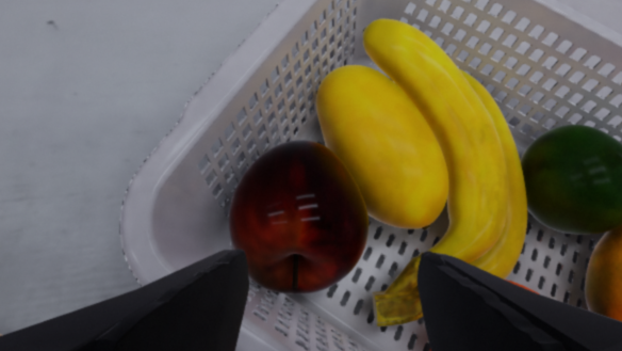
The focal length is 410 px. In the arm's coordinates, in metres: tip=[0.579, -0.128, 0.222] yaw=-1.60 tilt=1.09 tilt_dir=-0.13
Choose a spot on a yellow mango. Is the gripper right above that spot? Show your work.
Yellow mango: pixel (358, 95)
Where the gripper would land: (283, 299)
Offset right in the image ≈ 0.037 m
Offset up in the image ≈ 0.113 m
Image right, in the arm's axes = (cos(yaw), sin(yaw)) = (cos(-1.60), sin(-1.60)) = (-0.029, -1.000)
Image up, in the arm's axes = (-sin(yaw), cos(yaw)) = (1.000, -0.029)
Move = offset right × image right + offset up × image up = 0.037 × (-0.029, -1.000) + 0.113 × (1.000, -0.029) = (0.112, -0.040) m
Goal = tip + move = (0.579, -0.128) + (0.112, -0.040) = (0.691, -0.168) m
Distance to move = √(0.112² + (-0.040)²) = 0.119 m
Lined up (within 0.02 m)? 0.119 ≥ 0.02, so no
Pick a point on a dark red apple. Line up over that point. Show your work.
Dark red apple: pixel (289, 200)
Where the gripper would land: (283, 299)
Offset right in the image ≈ -0.003 m
Offset up in the image ≈ 0.040 m
Image right, in the arm's axes = (cos(yaw), sin(yaw)) = (cos(-1.60), sin(-1.60)) = (-0.029, -1.000)
Image up, in the arm's axes = (-sin(yaw), cos(yaw)) = (1.000, -0.029)
Move = offset right × image right + offset up × image up = -0.003 × (-0.029, -1.000) + 0.040 × (1.000, -0.029) = (0.040, 0.002) m
Goal = tip + move = (0.579, -0.128) + (0.040, 0.002) = (0.619, -0.126) m
Distance to move = √(0.040² + 0.002²) = 0.040 m
Lined up already (within 0.02 m)? 0.040 ≥ 0.02, so no
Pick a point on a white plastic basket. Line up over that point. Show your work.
White plastic basket: pixel (167, 211)
Where the gripper would land: (283, 299)
Offset right in the image ≈ -0.056 m
Offset up in the image ≈ 0.029 m
Image right, in the arm's axes = (cos(yaw), sin(yaw)) = (cos(-1.60), sin(-1.60)) = (-0.029, -1.000)
Image up, in the arm's axes = (-sin(yaw), cos(yaw)) = (1.000, -0.029)
Move = offset right × image right + offset up × image up = -0.056 × (-0.029, -1.000) + 0.029 × (1.000, -0.029) = (0.031, 0.055) m
Goal = tip + move = (0.579, -0.128) + (0.031, 0.055) = (0.610, -0.073) m
Distance to move = √(0.031² + 0.055²) = 0.063 m
Lined up already (within 0.02 m)? 0.063 ≥ 0.02, so no
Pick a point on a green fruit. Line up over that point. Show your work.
Green fruit: pixel (595, 197)
Where the gripper would land: (283, 299)
Offset right in the image ≈ 0.185 m
Offset up in the image ≈ 0.057 m
Image right, in the arm's axes = (cos(yaw), sin(yaw)) = (cos(-1.60), sin(-1.60)) = (-0.029, -1.000)
Image up, in the arm's axes = (-sin(yaw), cos(yaw)) = (1.000, -0.029)
Move = offset right × image right + offset up × image up = 0.185 × (-0.029, -1.000) + 0.057 × (1.000, -0.029) = (0.052, -0.187) m
Goal = tip + move = (0.579, -0.128) + (0.052, -0.187) = (0.631, -0.315) m
Distance to move = √(0.052² + (-0.187)²) = 0.194 m
Lined up already (within 0.02 m)? 0.194 ≥ 0.02, so no
